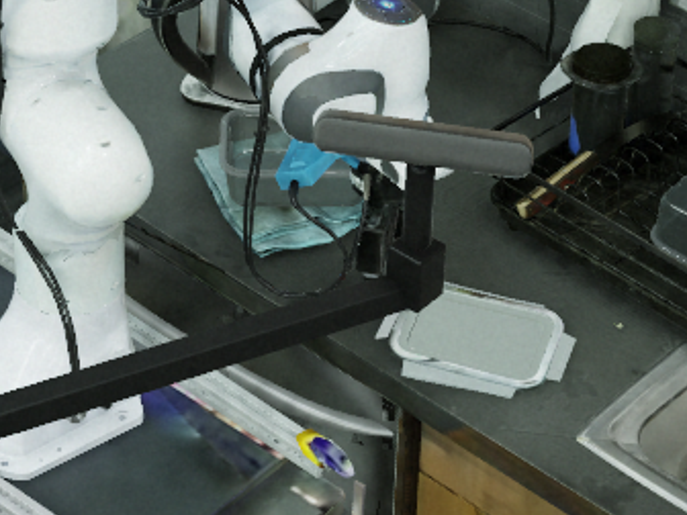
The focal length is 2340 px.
Query: How far off is the container lid at [491, 344] from whoever took this picture? Answer in a sentence.
Result: The depth is 8.5 feet.
Query: How far off is point [88, 377] from whoever took this picture? Answer in a sentence.
Result: The depth is 6.0 feet.
Query: How far off is point [438, 424] from whoever took this picture? Answer in a sentence.
Result: The depth is 8.4 feet.
Query: How far off is point [371, 76] from whoever took this picture? Answer in a sentence.
Result: The depth is 7.7 feet.
Query: How far off is point [369, 31] from whoever took this picture? Answer in a sentence.
Result: The depth is 7.7 feet.
Query: How far off is point [596, 444] from whoever took this picture? Answer in a sentence.
Result: The depth is 8.1 feet.
Query: Tell me how far into the scene point [23, 509] sits, measured from the camera. Answer in a sentence.
Result: It's about 7.6 feet away.
